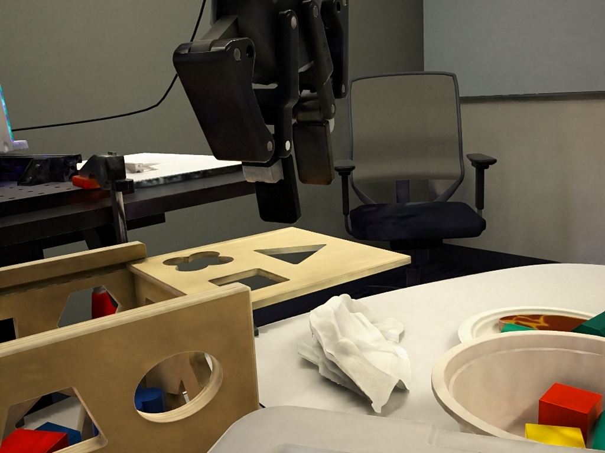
Question: how far away is the point at (596, 402) from the camera in this shot
In inches, please. Answer in a sentence.
Answer: The point at (596, 402) sits about 14.8 inches away.

Question: Can you tell me whether the crumpled white tissue @ (353, 331) or the chair @ (381, 222) is closer to the camera? Answer in a sentence.
Answer: The crumpled white tissue is closest.

Question: What's the z-distance of the wooden shape sorter cube @ (169, 304) from the camera (inches)? Answer in a sentence.
Answer: That's 10.9 inches.

Question: What distance separates the point at (315, 447) from the camera (inches)? Answer in a sentence.
Answer: That's 8.0 inches.

Question: Work out how far the point at (167, 378) is from the camera's viewpoint. In inches, please. Answer in a sentence.
Answer: It's 15.1 inches away.

Question: Which object has the greater depth, the point at (162, 161) or the point at (259, 25)? Answer in a sentence.
Answer: The point at (162, 161), it's more distant.

Question: Camera distance of the point at (216, 372) (inches)? Tell me briefly.
Answer: Estimated at 11.8 inches.

Question: Camera distance of the point at (551, 446) (inches)? Tell me briefly.
Answer: About 7.7 inches from the camera.

